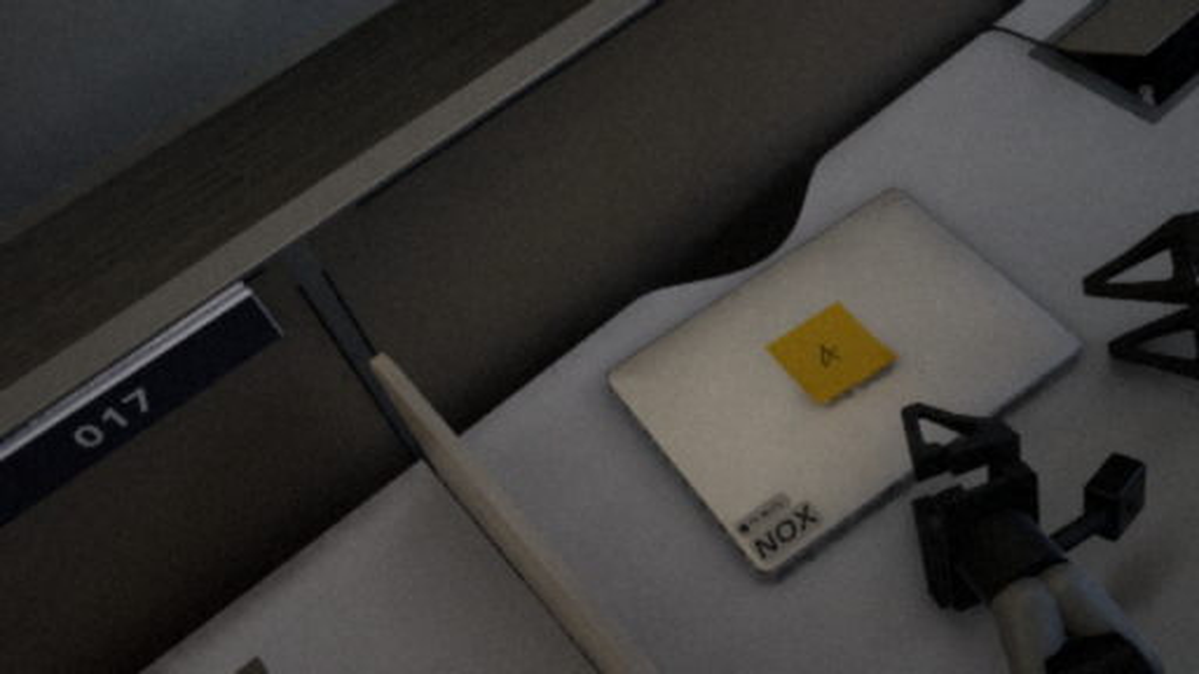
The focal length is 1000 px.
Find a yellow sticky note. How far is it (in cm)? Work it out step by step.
Pixel: (839, 335)
Edges: (791, 378), (866, 329)
Size in the image = sqrt((866 - 791)**2 + (378 - 329)**2) = 90 px
True size ~ 7.7 cm
Distance = focal length * true size / size in the image = 1000 * 7.7 / 90 = 85.6 cm
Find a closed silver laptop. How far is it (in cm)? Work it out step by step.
Pixel: (682, 389)
Edges: (682, 479), (984, 259)
Size in the image = sqrt((984 - 682)**2 + (479 - 259)**2) = 374 px
True size ~ 32.3 cm
Distance = focal length * true size / size in the image = 1000 * 32.3 / 374 = 86.4 cm
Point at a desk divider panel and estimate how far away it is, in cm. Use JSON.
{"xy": [584, 607], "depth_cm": 54.9}
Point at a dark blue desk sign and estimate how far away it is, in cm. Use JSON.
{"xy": [167, 387], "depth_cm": 61.7}
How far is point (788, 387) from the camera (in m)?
0.81
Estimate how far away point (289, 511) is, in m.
0.80
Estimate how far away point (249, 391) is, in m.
0.69
